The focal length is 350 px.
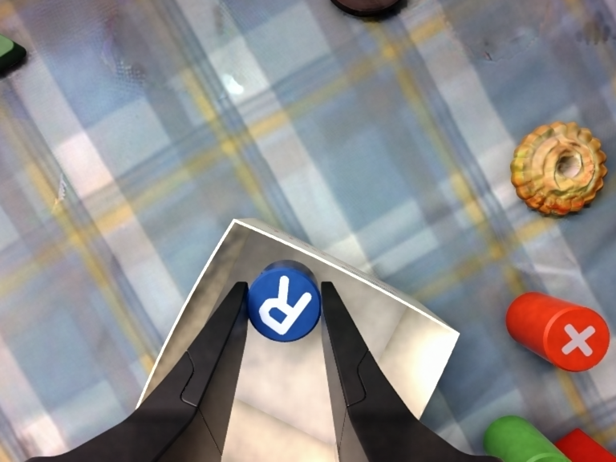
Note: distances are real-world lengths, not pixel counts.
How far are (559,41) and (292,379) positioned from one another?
0.211 metres

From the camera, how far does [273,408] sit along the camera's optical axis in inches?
6.94

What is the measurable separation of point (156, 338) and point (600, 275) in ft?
0.738

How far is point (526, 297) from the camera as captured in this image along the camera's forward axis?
171mm

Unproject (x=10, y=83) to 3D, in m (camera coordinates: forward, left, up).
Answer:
(0.172, 0.145, 0.072)

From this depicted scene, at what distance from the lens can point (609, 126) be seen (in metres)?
0.173

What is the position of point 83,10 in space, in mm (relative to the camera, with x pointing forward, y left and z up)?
(170, 109, 107)

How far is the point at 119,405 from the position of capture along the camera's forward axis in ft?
0.587

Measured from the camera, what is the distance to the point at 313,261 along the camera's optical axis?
17.3 centimetres

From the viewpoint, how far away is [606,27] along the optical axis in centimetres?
17.1

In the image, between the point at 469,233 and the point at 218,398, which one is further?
the point at 469,233

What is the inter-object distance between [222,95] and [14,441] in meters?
0.205

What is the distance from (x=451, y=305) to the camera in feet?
0.579

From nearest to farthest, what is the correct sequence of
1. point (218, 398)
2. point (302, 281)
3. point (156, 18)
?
1. point (218, 398)
2. point (302, 281)
3. point (156, 18)

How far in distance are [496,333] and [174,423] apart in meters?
0.158

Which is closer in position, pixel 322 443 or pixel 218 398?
pixel 218 398

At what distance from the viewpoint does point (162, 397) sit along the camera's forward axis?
91 mm
